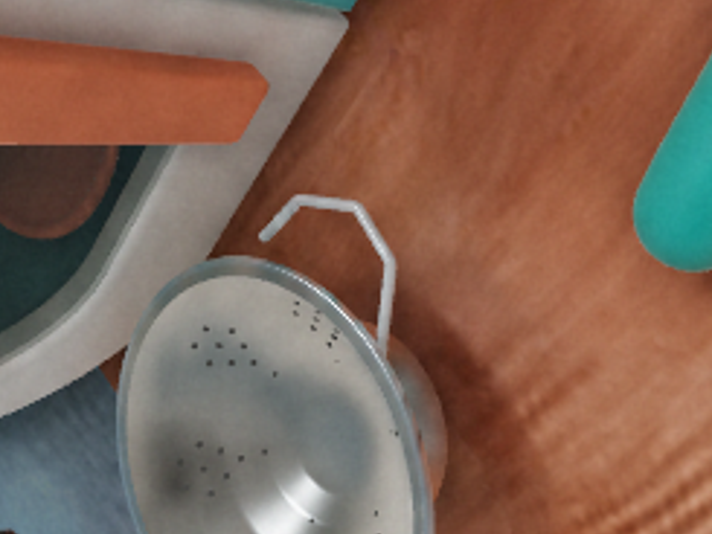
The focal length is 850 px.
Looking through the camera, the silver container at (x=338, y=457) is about 24.0 centimeters away.
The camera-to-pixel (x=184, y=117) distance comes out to 20.2 centimeters.
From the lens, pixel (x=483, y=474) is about 22.3 centimeters away.
